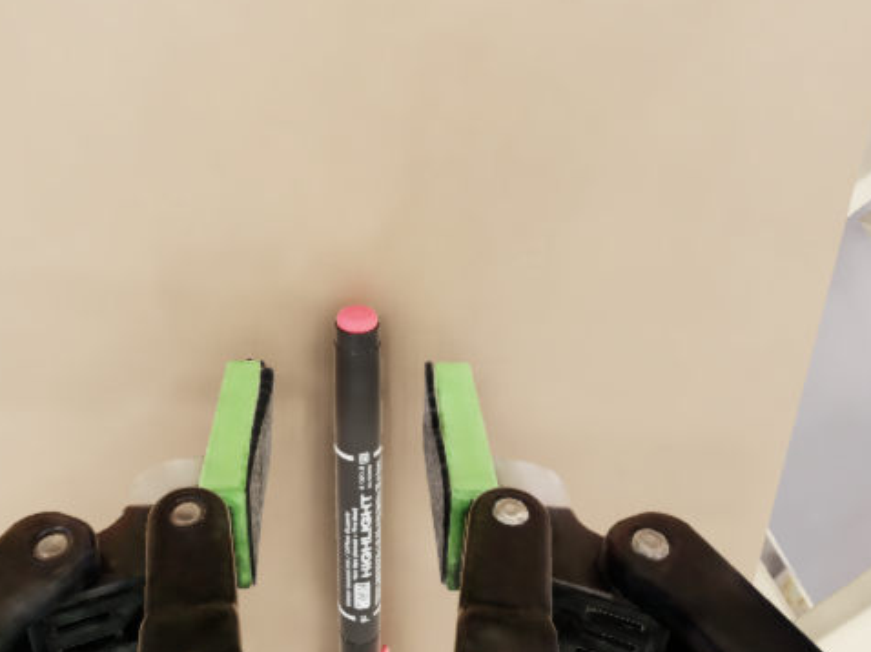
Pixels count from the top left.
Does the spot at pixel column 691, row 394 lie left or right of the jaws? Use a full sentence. Relative to the gripper, the spot at pixel column 691, row 394 is on the right.
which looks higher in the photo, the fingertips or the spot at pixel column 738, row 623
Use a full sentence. The fingertips are higher in the photo.
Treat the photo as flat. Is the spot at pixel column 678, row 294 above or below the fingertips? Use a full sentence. The spot at pixel column 678, row 294 appears above the fingertips in the photo.
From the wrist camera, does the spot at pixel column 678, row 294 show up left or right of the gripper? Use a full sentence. To bring the tool in line with the spot at pixel column 678, row 294, nudge it right.
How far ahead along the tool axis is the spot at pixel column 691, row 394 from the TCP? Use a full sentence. The remaining forward travel before the fingers are even with the spot at pixel column 691, row 394 is 16 millimetres.
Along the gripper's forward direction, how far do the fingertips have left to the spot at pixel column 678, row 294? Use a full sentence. Projected onto the approach axis, the distance from the fingertips to the spot at pixel column 678, row 294 comes to 16 millimetres.
